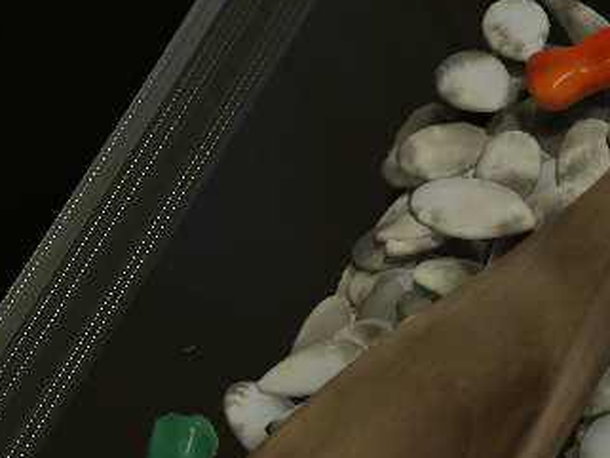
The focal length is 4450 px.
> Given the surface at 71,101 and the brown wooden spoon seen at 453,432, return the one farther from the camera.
the surface at 71,101
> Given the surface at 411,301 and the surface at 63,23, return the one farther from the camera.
the surface at 63,23
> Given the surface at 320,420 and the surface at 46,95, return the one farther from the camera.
the surface at 46,95
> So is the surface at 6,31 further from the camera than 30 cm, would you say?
yes
